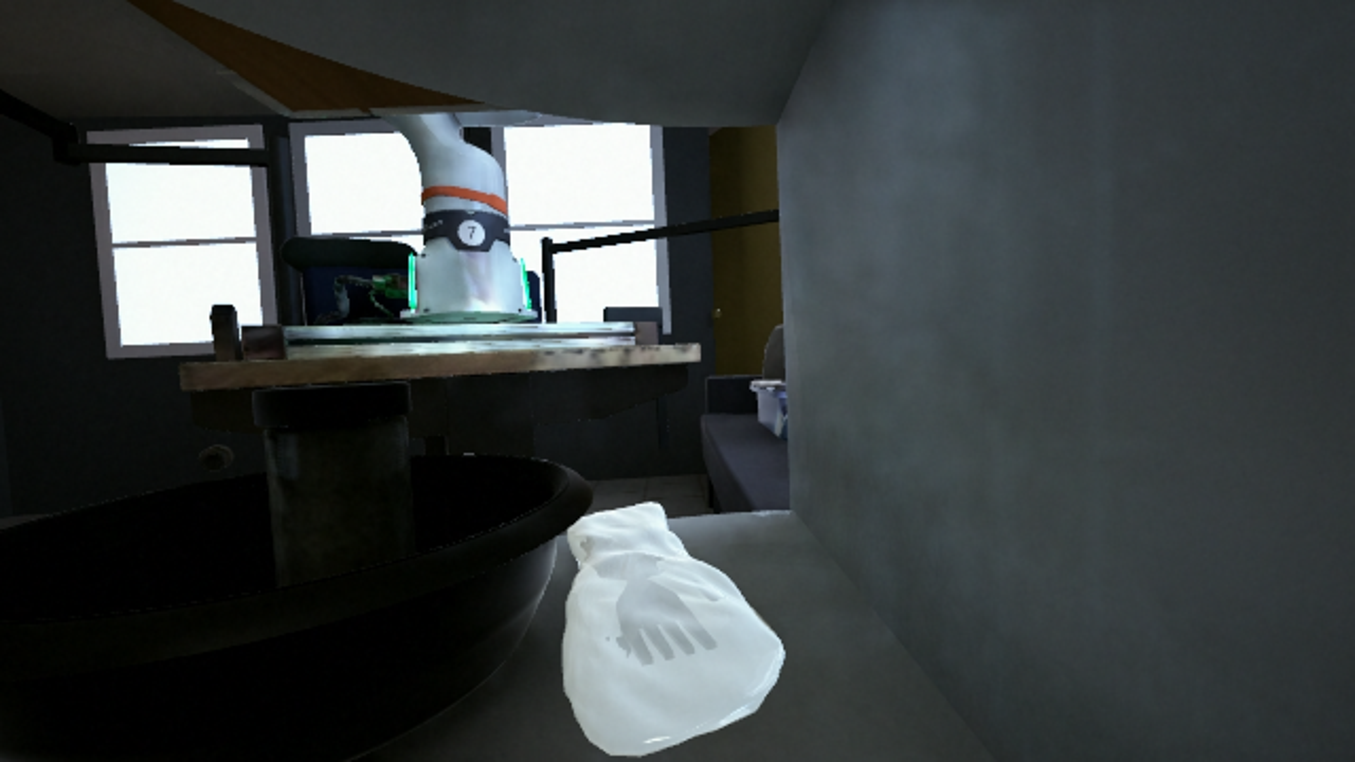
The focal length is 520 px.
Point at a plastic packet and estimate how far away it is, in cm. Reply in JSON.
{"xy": [640, 646], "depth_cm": 15.4}
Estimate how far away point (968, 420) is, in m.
0.127
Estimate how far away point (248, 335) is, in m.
0.577
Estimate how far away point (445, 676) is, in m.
0.136
